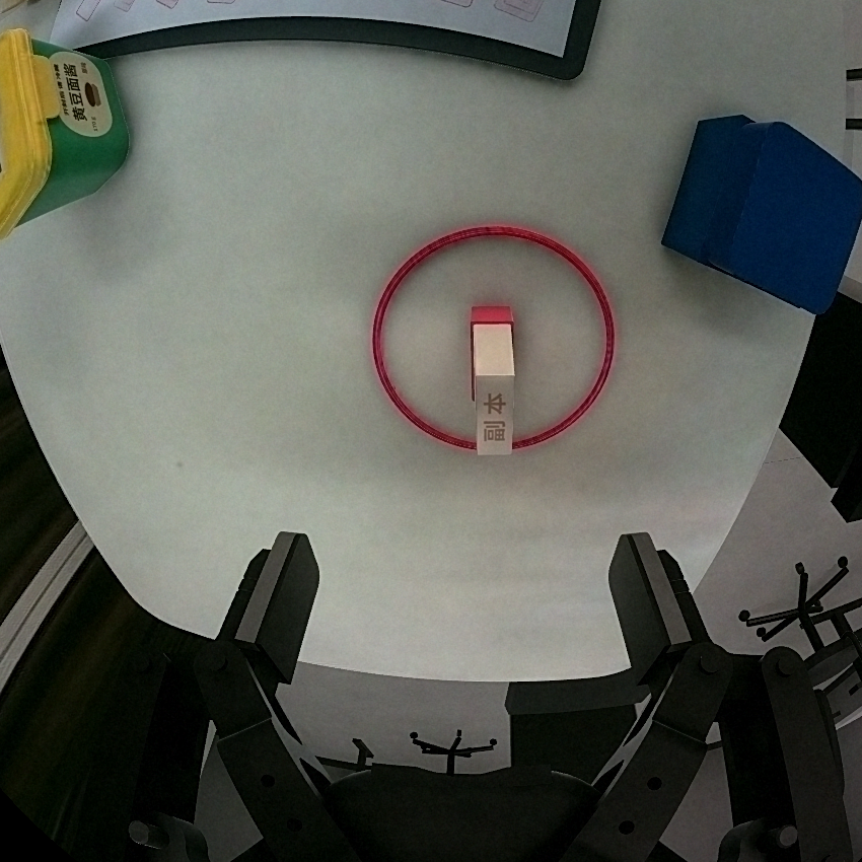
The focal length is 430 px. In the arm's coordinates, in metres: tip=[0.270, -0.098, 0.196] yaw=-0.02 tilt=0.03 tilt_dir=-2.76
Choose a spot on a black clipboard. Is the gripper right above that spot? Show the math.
Black clipboard: pixel (574, 63)
Going straight down, the gripper lands at: (471, 374)
Gap right in the picture ≈ 0.042 m
Gap up in the picture ≈ 0.145 m
Picture right, in the arm's axes = (cos(yaw), sin(yaw)) = (cos(-0.02), sin(-0.02)) = (1.000, -0.020)
Picture up, in the arm's axes = (-sin(yaw), cos(yaw)) = (0.020, 1.000)
Move = gap right × picture right + gap up × picture up = 0.042 × (1.000, -0.020) + 0.145 × (0.020, 1.000) = (0.045, 0.144) m
Goal = tip + move = (0.270, -0.098) + (0.045, 0.144) = (0.315, 0.046) m
Length of the move = √(0.045² + 0.144²) = 0.151 m
Lined up (within 0.02 m)? 0.151 ≥ 0.02, so no
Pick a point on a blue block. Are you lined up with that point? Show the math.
Blue block: pixel (729, 188)
Going straight down, the gripper lands at: (471, 374)
Gap right in the picture ≈ 0.094 m
Gap up in the picture ≈ 0.098 m
Picture right, in the arm's axes = (cos(yaw), sin(yaw)) = (cos(-0.02), sin(-0.02)) = (1.000, -0.020)
Picture up, in the arm's axes = (-sin(yaw), cos(yaw)) = (0.020, 1.000)
Move = gap right × picture right + gap up × picture up = 0.094 × (1.000, -0.020) + 0.098 × (0.020, 1.000) = (0.096, 0.096) m
Goal = tip + move = (0.270, -0.098) + (0.096, 0.096) = (0.366, -0.002) m
Length of the move = √(0.096² + 0.096²) = 0.136 m
Lined up (within 0.02 m)? 0.136 ≥ 0.02, so no
